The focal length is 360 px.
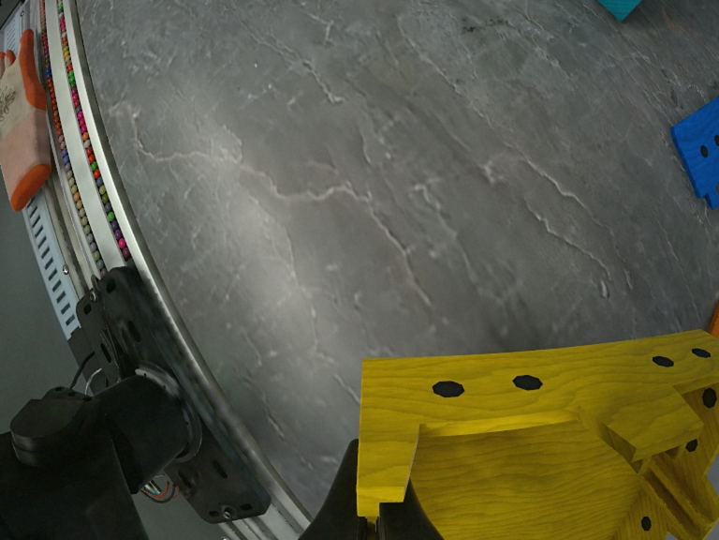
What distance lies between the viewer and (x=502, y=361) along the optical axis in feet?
0.32

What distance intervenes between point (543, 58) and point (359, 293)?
6.81 inches

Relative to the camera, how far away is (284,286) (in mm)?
199

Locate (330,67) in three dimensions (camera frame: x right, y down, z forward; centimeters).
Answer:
(-1.7, -11.5, 18.2)

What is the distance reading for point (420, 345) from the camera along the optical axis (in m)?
0.19

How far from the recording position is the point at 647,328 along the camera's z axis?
17.0 centimetres

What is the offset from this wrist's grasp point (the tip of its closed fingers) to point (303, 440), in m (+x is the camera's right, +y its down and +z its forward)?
(-0.038, 0.054, 0.113)

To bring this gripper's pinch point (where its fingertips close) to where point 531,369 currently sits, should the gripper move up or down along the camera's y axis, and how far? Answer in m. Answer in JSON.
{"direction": "up", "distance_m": 0.025}

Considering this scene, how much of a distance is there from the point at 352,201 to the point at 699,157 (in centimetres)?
22.5

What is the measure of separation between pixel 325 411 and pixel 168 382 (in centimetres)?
10.1

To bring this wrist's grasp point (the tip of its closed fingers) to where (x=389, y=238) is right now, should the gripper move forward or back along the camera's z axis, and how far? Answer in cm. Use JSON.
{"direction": "forward", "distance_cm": 9.3}

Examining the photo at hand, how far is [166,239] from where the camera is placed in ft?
0.68

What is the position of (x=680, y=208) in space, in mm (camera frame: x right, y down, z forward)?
(199, -38, 159)

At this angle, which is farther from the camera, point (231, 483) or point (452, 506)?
point (231, 483)

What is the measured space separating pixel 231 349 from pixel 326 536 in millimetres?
171

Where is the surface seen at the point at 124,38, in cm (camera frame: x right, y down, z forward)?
(-18.4, -18.1, 19.9)

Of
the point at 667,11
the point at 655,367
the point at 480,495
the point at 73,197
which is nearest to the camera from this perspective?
the point at 655,367

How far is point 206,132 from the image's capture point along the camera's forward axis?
19.7 centimetres

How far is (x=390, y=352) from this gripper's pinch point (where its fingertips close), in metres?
0.10

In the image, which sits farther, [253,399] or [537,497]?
[253,399]

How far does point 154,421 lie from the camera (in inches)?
6.75

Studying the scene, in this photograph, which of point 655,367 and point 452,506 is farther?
point 452,506

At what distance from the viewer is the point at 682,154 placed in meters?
0.15

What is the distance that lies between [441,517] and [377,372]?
0.08 metres

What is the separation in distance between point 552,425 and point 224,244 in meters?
0.19

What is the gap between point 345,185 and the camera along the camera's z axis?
18.8cm

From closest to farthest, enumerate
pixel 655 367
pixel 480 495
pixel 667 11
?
pixel 655 367 → pixel 480 495 → pixel 667 11
